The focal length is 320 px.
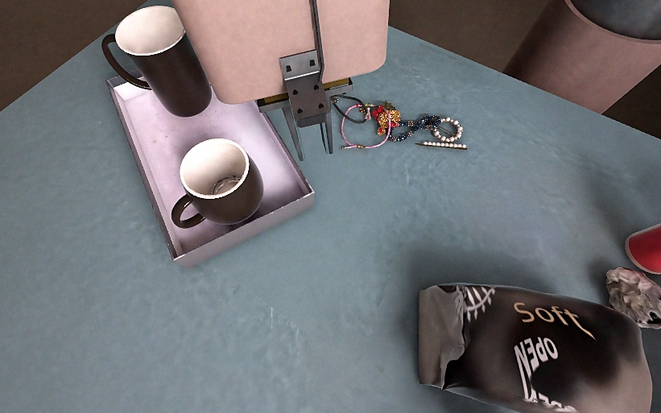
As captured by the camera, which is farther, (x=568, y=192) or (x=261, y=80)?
(x=568, y=192)

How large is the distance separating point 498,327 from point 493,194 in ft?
0.634

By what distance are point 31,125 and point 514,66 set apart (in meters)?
0.764

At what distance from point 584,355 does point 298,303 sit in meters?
0.244

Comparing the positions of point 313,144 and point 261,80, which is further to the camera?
point 313,144

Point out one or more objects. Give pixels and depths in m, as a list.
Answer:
- dark bead bracelet [418,124]: 0.434 m
- black soft package [570,386]: 0.234 m
- tall black mug [161,35]: 0.396 m
- short round black mug [241,199]: 0.327 m

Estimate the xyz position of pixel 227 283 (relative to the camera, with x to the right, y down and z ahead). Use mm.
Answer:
(-118, 88, 353)

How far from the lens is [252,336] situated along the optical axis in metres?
0.331

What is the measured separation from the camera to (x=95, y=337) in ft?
1.069

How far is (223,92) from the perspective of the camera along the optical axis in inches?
9.59

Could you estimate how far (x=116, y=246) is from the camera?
1.205ft

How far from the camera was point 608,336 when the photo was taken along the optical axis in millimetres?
255

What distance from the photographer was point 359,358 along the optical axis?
1.069 feet

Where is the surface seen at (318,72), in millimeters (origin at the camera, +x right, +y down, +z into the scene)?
(-10, -102, 242)

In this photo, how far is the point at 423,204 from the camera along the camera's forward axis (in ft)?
1.308

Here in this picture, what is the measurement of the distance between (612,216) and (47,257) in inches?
26.54

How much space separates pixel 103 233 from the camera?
1.225 ft

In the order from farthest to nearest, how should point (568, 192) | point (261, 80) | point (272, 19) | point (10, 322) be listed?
point (568, 192)
point (10, 322)
point (261, 80)
point (272, 19)
